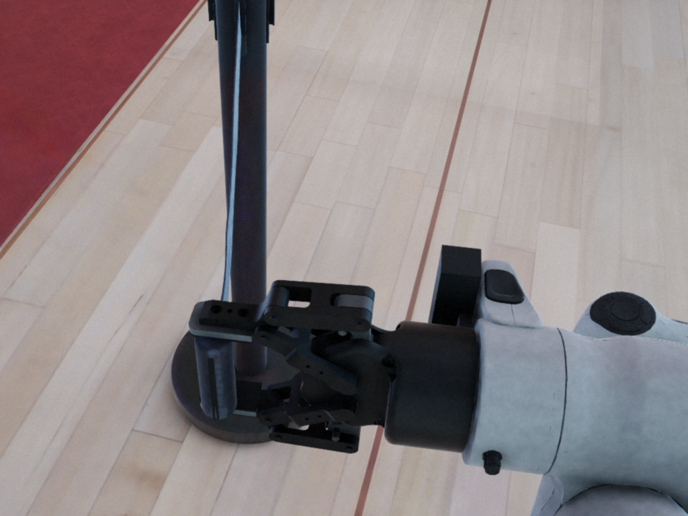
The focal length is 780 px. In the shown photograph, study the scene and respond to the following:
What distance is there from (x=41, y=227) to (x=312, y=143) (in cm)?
73.4

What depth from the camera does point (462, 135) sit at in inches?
87.16

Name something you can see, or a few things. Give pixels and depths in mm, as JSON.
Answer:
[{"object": "black stanchion", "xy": [242, 122], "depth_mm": 1054}]

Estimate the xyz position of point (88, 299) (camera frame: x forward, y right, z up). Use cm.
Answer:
(171.9, -56.1, -9.1)

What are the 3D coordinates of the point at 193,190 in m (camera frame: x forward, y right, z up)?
(1.989, -0.383, 0.171)

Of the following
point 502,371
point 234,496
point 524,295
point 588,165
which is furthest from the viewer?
point 588,165

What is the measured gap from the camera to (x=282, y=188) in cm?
201.3

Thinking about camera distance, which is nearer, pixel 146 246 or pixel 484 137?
pixel 146 246

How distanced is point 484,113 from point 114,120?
1.057 metres

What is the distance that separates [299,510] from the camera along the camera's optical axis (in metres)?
1.401

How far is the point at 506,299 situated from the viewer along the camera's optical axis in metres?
0.481

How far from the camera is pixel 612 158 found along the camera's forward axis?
7.140ft

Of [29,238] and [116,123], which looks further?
[116,123]

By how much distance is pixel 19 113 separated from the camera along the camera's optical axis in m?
2.171

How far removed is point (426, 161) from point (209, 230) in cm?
62.7

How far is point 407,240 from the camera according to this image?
1902 millimetres

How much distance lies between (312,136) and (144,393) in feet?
3.010

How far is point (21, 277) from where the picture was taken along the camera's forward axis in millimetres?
1754
